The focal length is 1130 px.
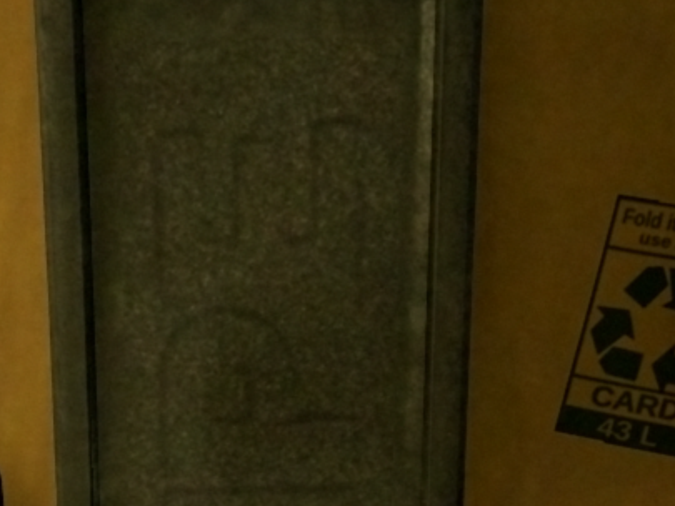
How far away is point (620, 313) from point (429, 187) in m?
0.102

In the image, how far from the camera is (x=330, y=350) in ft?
0.438

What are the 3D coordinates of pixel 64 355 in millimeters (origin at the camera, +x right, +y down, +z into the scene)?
(-32, 12, 131)

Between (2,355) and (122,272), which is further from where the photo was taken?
(2,355)

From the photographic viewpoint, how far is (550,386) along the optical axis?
22.3 cm

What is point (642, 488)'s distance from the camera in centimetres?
22.8

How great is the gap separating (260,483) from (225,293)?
0.95 inches

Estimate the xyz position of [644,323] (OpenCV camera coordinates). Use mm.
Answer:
(59, 14, 220)

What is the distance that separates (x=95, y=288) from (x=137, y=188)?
0.042 ft

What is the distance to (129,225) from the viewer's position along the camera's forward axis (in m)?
0.129

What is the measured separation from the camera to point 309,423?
13.6cm

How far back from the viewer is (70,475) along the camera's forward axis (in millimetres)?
135

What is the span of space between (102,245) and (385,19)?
4.1 cm

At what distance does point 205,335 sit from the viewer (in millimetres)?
133

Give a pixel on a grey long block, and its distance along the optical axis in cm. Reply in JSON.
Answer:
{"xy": [334, 333], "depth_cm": 13.3}

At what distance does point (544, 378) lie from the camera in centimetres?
22.2

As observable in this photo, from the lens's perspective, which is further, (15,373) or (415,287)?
(15,373)
